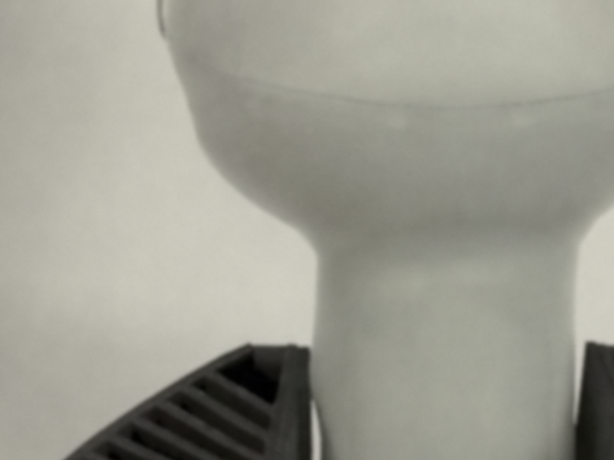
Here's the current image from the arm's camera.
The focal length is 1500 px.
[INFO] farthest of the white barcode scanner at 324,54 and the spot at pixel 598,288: the spot at pixel 598,288
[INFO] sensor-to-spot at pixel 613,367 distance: 17.0 centimetres
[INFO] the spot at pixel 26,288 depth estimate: 31.7 centimetres
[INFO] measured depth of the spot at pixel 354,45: 14.0 centimetres
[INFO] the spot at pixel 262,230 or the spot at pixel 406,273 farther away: the spot at pixel 262,230
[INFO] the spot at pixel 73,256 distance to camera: 31.7 centimetres
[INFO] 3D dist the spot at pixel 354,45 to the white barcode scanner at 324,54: 0.3 centimetres
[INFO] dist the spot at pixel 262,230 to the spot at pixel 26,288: 5.1 centimetres
